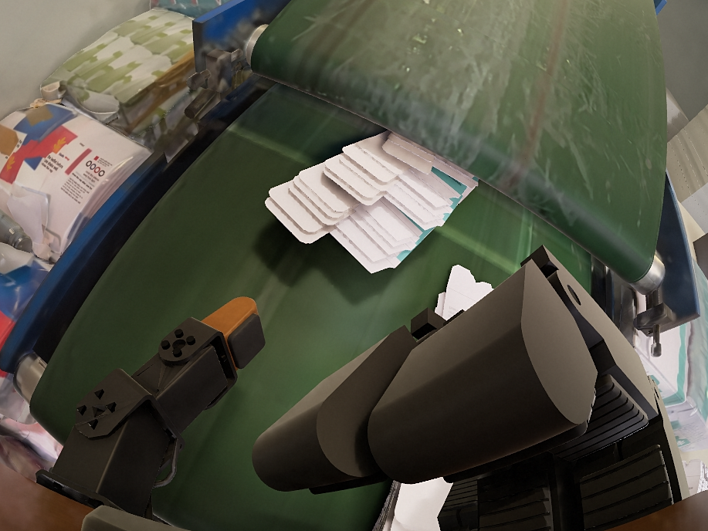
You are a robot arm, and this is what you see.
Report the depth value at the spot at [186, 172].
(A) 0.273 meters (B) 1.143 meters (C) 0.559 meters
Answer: (A)
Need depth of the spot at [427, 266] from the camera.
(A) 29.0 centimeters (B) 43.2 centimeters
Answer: (A)
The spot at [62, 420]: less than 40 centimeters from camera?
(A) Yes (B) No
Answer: (A)
